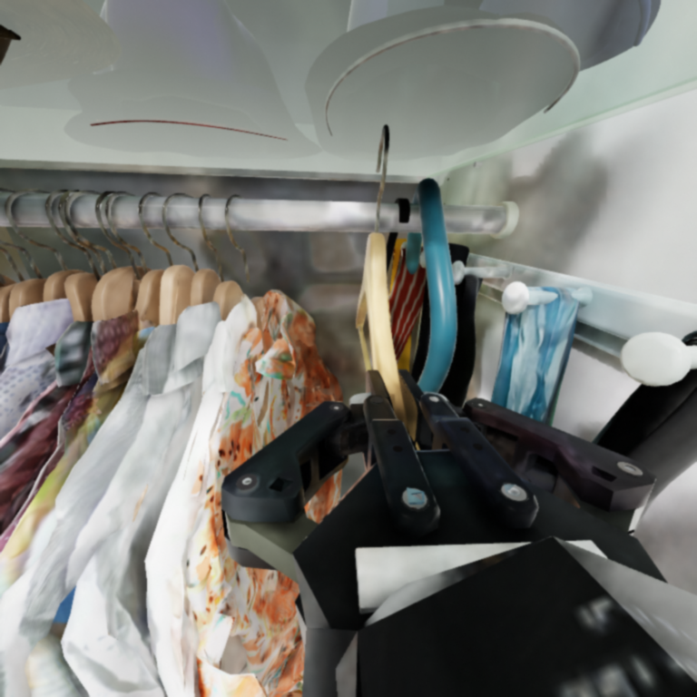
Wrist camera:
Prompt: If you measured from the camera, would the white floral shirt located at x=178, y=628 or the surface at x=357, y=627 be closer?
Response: surface at x=357, y=627

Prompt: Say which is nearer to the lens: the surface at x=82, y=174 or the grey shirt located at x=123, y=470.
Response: grey shirt located at x=123, y=470

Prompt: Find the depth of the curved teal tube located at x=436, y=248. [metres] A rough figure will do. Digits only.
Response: 0.20

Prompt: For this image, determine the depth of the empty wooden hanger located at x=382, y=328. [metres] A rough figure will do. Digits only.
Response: 0.18

